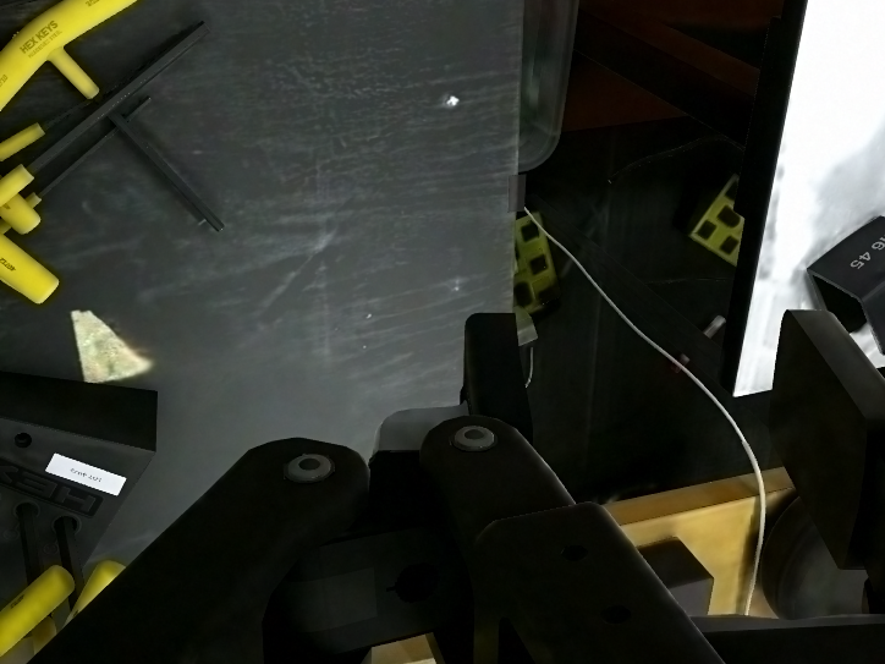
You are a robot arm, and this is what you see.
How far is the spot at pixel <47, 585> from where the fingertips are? About 430 mm straight-line.
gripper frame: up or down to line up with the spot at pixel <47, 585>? You'd move down.
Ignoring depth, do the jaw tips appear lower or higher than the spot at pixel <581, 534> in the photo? The jaw tips are higher in the photo.
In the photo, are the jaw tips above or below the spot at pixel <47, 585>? In the photo, the jaw tips are above the spot at pixel <47, 585>.
